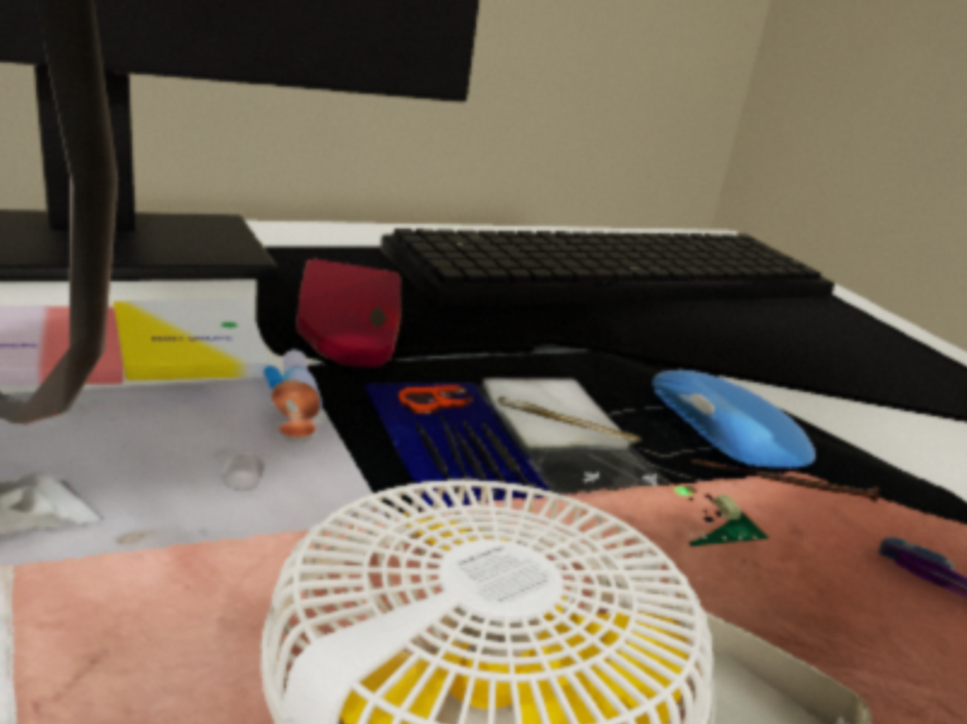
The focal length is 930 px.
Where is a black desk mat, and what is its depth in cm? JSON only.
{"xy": [773, 335], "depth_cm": 76.9}
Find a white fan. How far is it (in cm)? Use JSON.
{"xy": [455, 689], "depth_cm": 33.4}
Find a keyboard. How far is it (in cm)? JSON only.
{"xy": [696, 258], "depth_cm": 85.1}
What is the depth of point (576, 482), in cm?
50.8
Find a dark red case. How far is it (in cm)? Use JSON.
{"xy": [357, 335], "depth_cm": 59.7}
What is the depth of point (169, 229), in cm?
72.6
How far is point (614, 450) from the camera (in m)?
0.545
